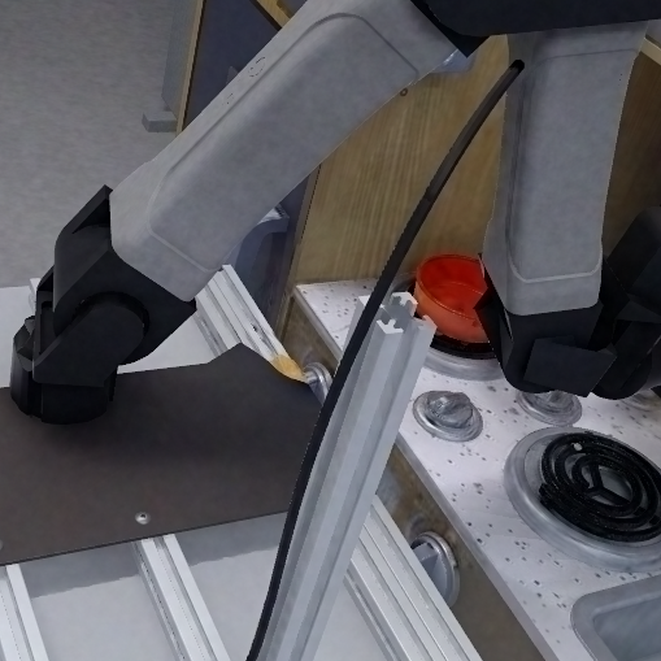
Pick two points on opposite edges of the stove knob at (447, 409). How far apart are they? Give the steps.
Real size ~ 3.7 cm
Edges: (424, 409), (472, 409)
Size in pixels = 472 - 424 = 48 px
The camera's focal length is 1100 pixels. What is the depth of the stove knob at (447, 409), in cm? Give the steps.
Distance = focal length * real size / size in pixels = 1100 * 3.7 / 48 = 84.8 cm
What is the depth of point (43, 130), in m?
2.260
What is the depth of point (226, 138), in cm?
54.8
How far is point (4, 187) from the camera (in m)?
2.064
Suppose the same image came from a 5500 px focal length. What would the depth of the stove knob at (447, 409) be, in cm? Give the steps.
Distance = focal length * real size / size in pixels = 5500 * 3.7 / 48 = 424.0 cm
